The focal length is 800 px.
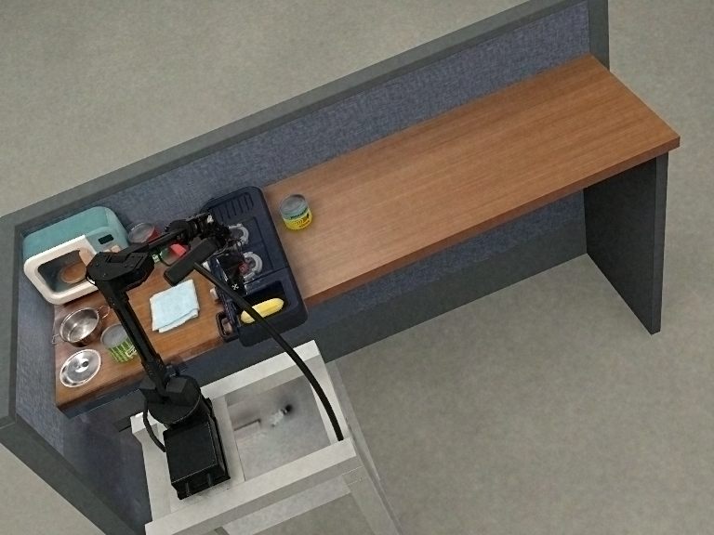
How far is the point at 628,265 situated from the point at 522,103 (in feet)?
1.922

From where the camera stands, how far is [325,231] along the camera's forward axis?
1.781 metres

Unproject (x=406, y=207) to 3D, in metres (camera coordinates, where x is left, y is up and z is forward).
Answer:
(-0.110, 0.133, 1.767)

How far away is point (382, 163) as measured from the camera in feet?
6.194

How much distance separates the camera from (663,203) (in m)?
1.869

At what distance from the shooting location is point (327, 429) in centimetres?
148.3

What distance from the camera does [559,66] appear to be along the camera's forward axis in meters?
1.963

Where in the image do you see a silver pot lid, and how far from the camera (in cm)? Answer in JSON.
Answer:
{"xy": [73, 373], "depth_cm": 167.5}

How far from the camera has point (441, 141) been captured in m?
1.886

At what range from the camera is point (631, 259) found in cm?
214.3

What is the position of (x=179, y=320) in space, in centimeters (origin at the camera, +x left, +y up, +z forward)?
(37.8, -11.4, 170.6)

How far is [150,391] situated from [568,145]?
40.57 inches

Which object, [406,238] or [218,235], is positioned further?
[406,238]

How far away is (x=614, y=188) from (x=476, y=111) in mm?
432

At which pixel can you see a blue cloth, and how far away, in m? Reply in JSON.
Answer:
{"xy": [187, 307], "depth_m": 1.720}

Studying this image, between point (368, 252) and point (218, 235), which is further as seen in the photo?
point (368, 252)

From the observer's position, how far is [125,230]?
185.7cm

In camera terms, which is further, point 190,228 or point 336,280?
point 336,280

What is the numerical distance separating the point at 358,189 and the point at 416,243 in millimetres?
242
